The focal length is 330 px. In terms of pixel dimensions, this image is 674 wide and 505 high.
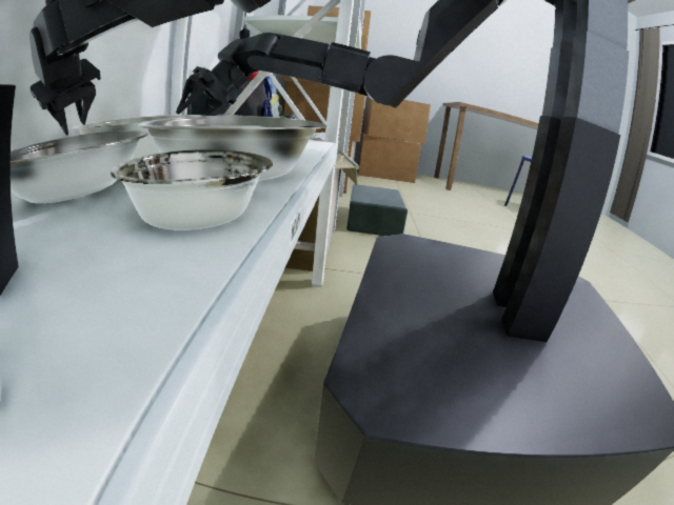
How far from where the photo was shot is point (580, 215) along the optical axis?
0.37m

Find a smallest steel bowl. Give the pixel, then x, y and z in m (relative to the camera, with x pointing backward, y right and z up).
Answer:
(200,176), at (-0.298, -0.136, 0.076)

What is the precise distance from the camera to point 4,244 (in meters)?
0.12

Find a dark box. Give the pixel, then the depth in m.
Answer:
[389, 208], 1.399 m

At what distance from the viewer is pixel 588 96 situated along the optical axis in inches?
12.00

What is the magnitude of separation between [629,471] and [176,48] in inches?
52.85

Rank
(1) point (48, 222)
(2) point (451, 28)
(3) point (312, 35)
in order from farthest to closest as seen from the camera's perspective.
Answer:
1. (3) point (312, 35)
2. (2) point (451, 28)
3. (1) point (48, 222)

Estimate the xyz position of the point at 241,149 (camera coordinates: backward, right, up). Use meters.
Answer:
(-0.320, -0.100, 0.108)

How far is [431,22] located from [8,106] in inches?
24.68

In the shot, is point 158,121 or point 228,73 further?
point 228,73

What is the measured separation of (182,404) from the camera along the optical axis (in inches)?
3.87

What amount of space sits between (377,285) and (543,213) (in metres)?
0.31

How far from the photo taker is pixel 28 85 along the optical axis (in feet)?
1.07

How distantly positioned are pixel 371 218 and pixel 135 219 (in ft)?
4.06

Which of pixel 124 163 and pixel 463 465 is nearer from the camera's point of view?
pixel 124 163

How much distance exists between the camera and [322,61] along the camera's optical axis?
0.54 metres

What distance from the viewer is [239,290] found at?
0.16 m

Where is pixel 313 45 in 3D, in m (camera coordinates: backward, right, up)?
(-0.542, -0.046, 0.402)

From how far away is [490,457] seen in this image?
10.90 inches
